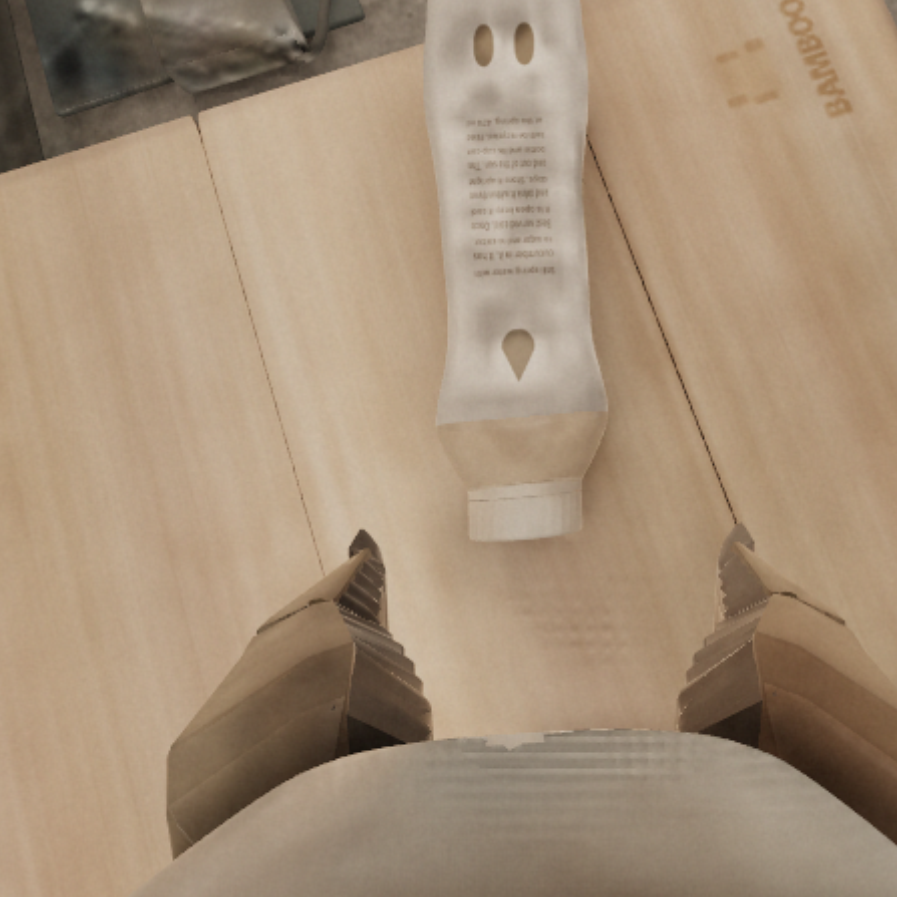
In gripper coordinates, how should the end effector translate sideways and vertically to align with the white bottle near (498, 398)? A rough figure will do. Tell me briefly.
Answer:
Move 2 centimeters left and 4 centimeters up.
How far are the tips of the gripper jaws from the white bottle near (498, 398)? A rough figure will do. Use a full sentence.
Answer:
The white bottle near (498, 398) sits 6 centimeters from the gripper's fingertips.
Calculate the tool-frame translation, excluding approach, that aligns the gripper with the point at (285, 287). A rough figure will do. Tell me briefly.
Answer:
You'd move 11 centimeters left and 7 centimeters up.
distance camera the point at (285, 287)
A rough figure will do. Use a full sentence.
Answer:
Along the camera's viewing axis, the point at (285, 287) is 29 centimeters out.
